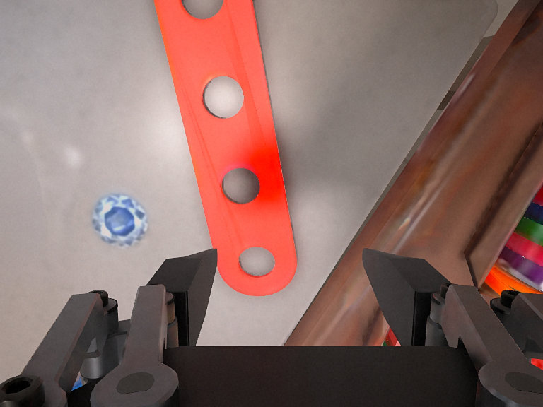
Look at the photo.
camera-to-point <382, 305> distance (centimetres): 13.1
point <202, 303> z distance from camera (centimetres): 12.4
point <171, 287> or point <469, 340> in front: point <469, 340>
